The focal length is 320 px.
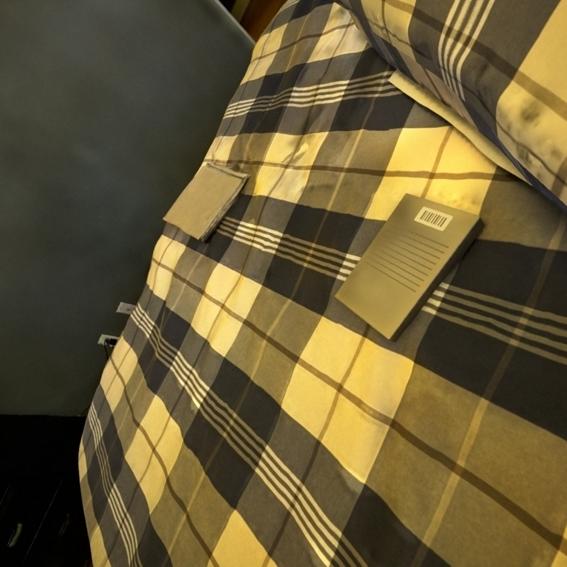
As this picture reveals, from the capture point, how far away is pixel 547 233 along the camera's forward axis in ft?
1.054

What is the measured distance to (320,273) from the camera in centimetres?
50.9

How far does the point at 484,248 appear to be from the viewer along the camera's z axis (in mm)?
359

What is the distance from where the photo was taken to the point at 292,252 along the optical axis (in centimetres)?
56.3

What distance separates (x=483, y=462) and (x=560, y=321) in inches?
5.85

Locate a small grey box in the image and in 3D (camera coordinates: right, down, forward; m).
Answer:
(379,282), at (0.123, -0.001, 0.410)

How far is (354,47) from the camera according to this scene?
61.4cm

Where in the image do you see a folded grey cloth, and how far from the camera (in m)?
(219, 197), 0.735 m

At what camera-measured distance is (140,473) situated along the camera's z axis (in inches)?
24.72

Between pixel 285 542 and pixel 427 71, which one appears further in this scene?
pixel 285 542

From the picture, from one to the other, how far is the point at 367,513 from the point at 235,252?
19.57 inches

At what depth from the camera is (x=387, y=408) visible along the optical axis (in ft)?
1.212

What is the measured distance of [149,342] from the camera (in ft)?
2.534

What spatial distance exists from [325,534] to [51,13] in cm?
212.8

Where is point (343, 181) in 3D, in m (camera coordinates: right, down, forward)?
(0.100, -0.171, 0.535)

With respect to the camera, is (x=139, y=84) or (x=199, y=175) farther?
(x=139, y=84)

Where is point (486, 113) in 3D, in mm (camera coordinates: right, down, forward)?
(162, -136, 254)

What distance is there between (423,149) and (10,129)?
183.4cm

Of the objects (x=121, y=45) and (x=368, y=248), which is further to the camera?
(x=121, y=45)
